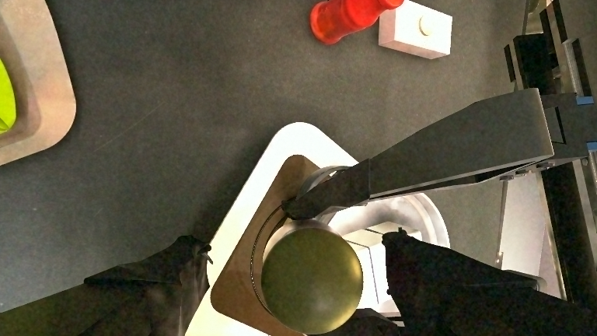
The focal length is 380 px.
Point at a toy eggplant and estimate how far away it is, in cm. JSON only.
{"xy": [309, 268], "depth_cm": 8.1}
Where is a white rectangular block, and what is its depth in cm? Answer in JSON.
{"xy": [420, 21], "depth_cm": 32.7}
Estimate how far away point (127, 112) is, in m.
0.233
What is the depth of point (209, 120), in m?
0.259
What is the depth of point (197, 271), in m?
0.096
